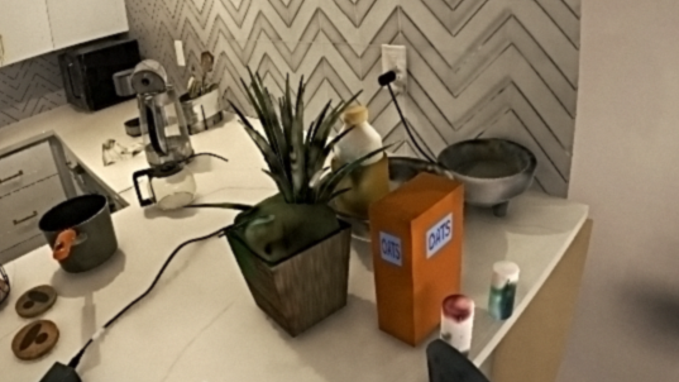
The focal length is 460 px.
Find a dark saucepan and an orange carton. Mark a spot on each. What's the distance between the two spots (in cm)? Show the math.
Dark saucepan: pixel (70, 223), depth ~ 88.8 cm
Orange carton: pixel (402, 283), depth ~ 57.4 cm
Difference in the image plane ~ 73.5 cm
Depth difference = 88.8 - 57.4 = 31.4 cm
Total distance = sqrt(difference in the image plane**2 + depth difference**2) = sqrt(73.5**2 + 31.4**2) = 79.9 cm
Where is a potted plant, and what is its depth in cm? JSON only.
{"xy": [310, 280], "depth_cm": 62.2}
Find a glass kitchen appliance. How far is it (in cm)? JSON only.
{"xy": [168, 128], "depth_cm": 124.7}
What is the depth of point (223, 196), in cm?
110.0
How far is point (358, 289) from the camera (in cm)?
74.4
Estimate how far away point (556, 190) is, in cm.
96.7
